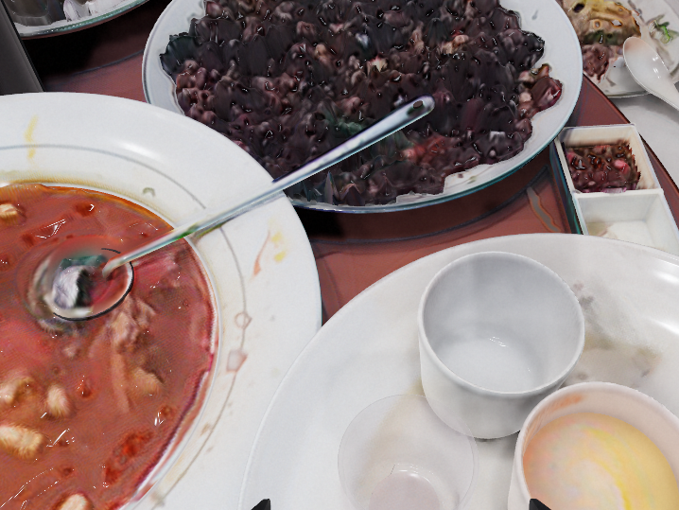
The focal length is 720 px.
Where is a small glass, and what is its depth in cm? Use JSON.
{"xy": [403, 450], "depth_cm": 33.0}
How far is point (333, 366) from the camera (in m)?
0.36
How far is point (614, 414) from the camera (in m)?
0.31
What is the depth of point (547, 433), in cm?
30.4
